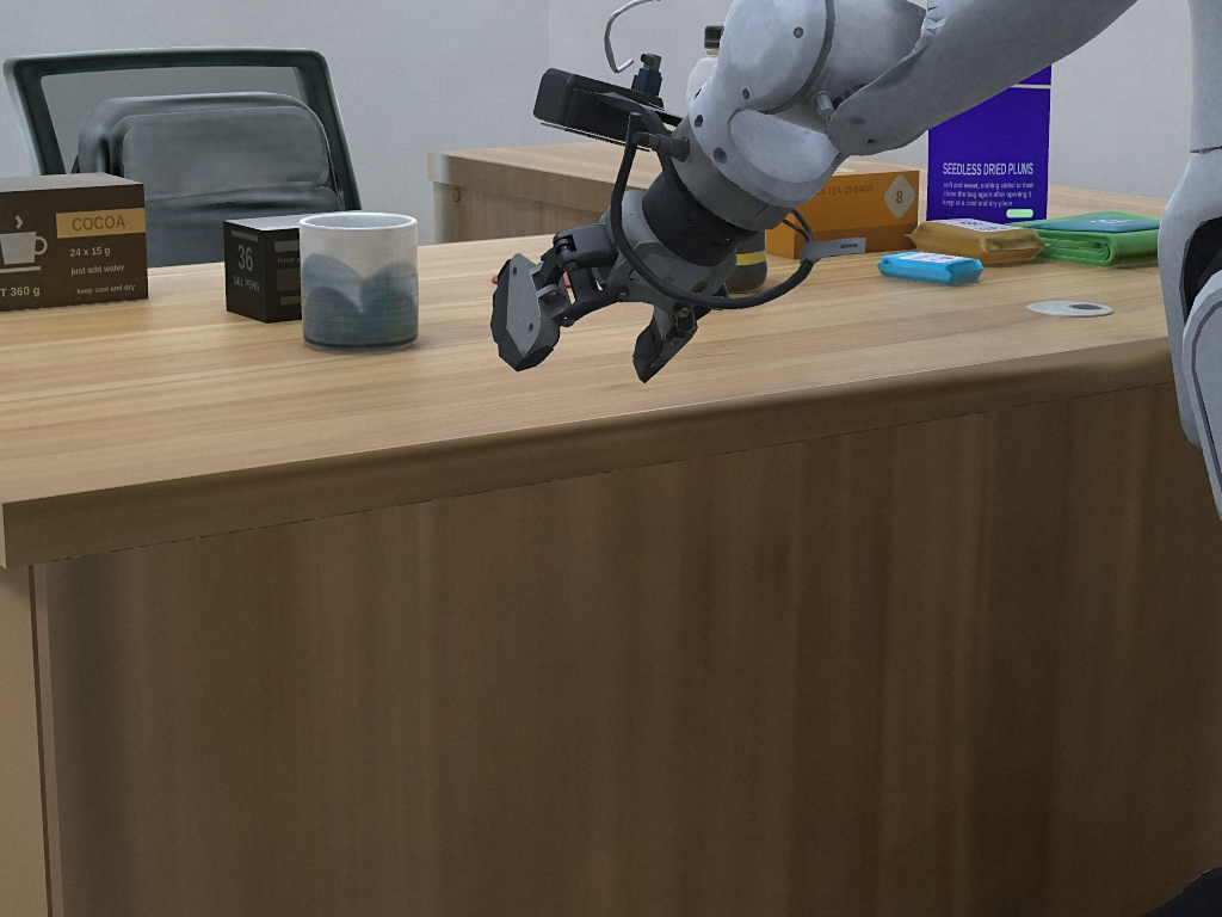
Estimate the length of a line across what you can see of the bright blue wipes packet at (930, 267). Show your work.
True span ≈ 9.3 cm
Endpoints: (879, 261), (980, 274)
Span in pixels = √((980 − 879)² + (274 − 261)²) = 102 px
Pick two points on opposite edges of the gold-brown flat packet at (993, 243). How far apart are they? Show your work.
True span ≈ 12.7 cm
Endpoints: (913, 230), (1039, 251)
Span in pixels = √((1039 − 913)² + (251 − 230)²) = 128 px
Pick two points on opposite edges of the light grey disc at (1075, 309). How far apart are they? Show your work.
True span ≈ 7.3 cm
Endpoints: (1025, 309), (1111, 309)
Span in pixels = 1111 − 1025 = 86 px
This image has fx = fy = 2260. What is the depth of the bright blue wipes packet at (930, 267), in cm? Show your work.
Distance from the camera = focal length × true span / span in pixels = 2260 × 9.3 / 102 = 206.1 cm
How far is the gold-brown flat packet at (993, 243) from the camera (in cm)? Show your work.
Distance from the camera = focal length × true span / span in pixels = 2260 × 12.7 / 128 = 224.2 cm
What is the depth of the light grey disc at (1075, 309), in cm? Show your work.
Distance from the camera = focal length × true span / span in pixels = 2260 × 7.3 / 86 = 191.8 cm
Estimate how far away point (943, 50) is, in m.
1.08
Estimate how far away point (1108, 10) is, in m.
1.09
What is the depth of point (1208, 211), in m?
1.43
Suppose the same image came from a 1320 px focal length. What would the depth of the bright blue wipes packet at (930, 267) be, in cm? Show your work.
Distance from the camera = focal length × true span / span in pixels = 1320 × 9.3 / 102 = 120.4 cm
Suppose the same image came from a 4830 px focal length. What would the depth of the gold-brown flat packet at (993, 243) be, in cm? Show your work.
Distance from the camera = focal length × true span / span in pixels = 4830 × 12.7 / 128 = 479.2 cm
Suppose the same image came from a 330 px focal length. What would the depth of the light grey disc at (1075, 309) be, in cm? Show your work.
Distance from the camera = focal length × true span / span in pixels = 330 × 7.3 / 86 = 28.0 cm
